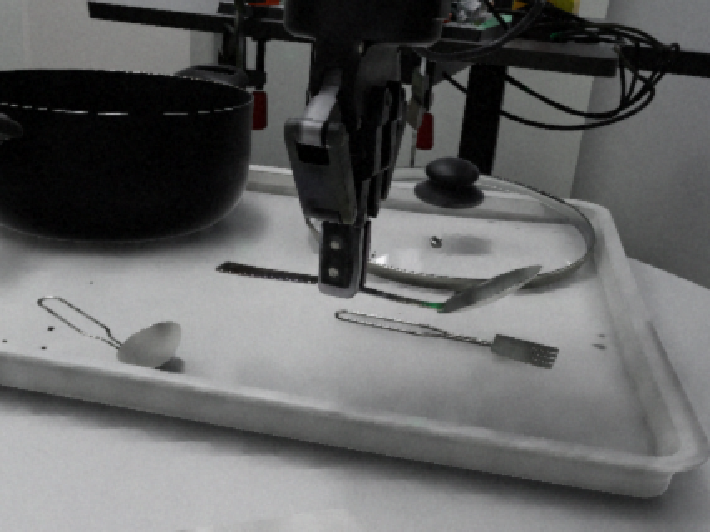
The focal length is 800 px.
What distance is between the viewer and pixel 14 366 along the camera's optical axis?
407 millimetres

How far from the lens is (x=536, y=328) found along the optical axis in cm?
53.0

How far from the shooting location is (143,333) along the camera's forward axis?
16.50 inches

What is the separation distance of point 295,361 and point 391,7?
0.209m

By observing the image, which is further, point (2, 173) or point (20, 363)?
point (2, 173)

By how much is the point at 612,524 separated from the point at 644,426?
7.9cm

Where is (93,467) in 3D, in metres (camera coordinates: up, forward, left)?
(-0.090, 0.356, 0.116)

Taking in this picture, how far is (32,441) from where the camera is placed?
37.1 cm

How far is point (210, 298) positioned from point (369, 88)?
22.2 centimetres

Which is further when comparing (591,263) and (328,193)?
(591,263)

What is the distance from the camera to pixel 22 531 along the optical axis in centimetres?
31.3

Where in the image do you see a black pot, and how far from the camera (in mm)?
(15,153), 570 mm

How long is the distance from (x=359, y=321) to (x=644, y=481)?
206 millimetres

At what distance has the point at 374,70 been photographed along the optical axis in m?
0.372

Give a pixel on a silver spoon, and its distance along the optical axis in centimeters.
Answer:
(469,298), 40.6 centimeters

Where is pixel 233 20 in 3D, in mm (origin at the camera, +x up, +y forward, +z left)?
(272, 889, 135)

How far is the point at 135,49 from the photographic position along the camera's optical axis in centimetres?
219.6

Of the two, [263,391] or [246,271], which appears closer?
[263,391]

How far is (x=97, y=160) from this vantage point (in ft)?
1.867

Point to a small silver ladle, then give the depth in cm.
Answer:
(147, 341), 42.0 cm

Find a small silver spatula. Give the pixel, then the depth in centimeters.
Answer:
(517,346), 49.4 centimeters
